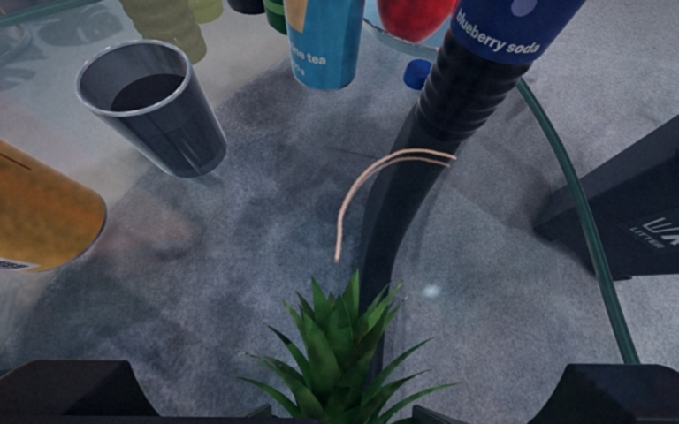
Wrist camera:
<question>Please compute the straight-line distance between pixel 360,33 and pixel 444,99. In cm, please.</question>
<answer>9.5 centimetres</answer>
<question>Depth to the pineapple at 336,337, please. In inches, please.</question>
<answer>4.5 inches</answer>
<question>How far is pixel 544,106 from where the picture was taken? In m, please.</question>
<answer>0.796 metres</answer>
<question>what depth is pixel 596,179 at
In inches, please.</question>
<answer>20.1 inches</answer>
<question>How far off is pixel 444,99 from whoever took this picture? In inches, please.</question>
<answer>7.4 inches</answer>
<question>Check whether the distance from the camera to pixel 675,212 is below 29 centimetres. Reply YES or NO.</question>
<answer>NO</answer>
